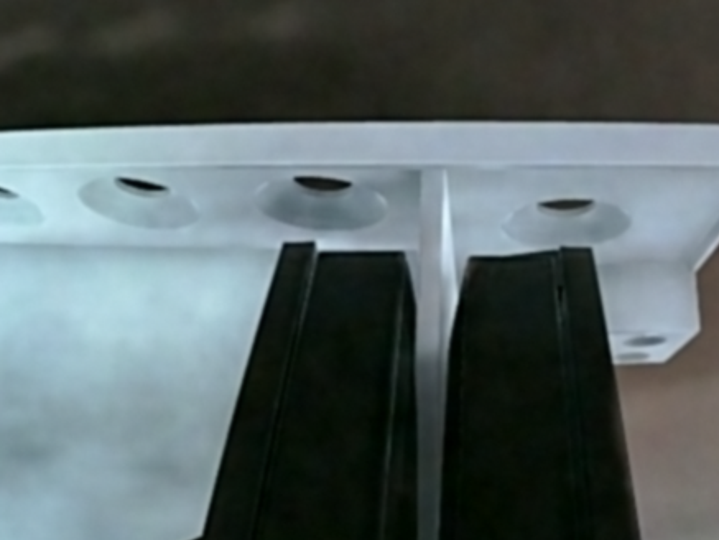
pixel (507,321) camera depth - 8.2 cm
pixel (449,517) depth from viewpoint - 6.6 cm
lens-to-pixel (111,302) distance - 12.5 cm
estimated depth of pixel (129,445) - 11.6 cm
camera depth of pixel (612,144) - 8.4 cm
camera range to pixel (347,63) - 14.6 cm
